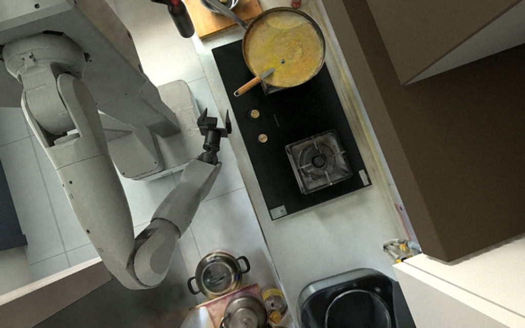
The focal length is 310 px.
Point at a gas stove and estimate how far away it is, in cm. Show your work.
Position in the image: (348, 166)
Opposite edges: (296, 169), (346, 150)
Apparent span = √((346 - 296)² + (169 - 150)²) = 53 px
True span ≈ 21.2 cm
Distance = focal length · true span / apparent span = 310 · 21.2 / 53 = 124.0 cm
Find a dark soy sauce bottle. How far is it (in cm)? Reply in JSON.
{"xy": [183, 20], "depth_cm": 113.2}
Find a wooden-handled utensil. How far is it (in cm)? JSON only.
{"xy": [241, 90], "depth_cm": 111.1}
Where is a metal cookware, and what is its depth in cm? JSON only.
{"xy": [230, 253], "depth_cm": 194.3}
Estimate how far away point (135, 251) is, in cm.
75.4
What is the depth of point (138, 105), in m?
1.171
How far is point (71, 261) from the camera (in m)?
1.990
